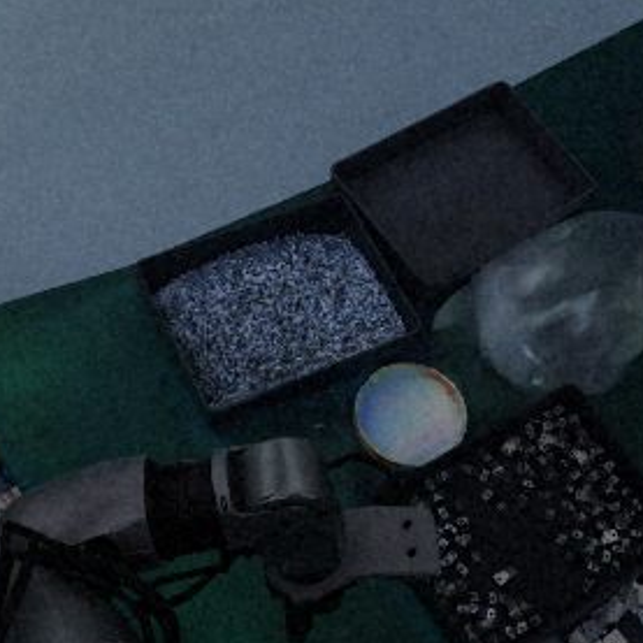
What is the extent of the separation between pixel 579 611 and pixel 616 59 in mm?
627

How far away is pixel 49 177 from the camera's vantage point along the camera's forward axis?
2072mm

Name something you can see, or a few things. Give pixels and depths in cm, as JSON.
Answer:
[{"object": "clear bag", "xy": [604, 284], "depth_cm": 120.9}, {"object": "empty tray", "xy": [490, 200], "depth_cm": 125.4}]

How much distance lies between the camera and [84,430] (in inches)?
42.66

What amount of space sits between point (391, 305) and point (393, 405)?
0.092 meters

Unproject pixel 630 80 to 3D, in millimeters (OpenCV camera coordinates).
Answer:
(327, -256, 1361)

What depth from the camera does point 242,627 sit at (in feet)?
3.350

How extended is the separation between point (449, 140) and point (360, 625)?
0.496 metres

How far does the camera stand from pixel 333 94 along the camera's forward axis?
7.334 ft

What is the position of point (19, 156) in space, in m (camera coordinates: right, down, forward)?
(-0.463, -0.255, 2.083)

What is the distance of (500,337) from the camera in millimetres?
1172

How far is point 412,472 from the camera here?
1.066 meters

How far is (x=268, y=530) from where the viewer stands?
30.69 inches

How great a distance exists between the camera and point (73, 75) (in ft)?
7.132
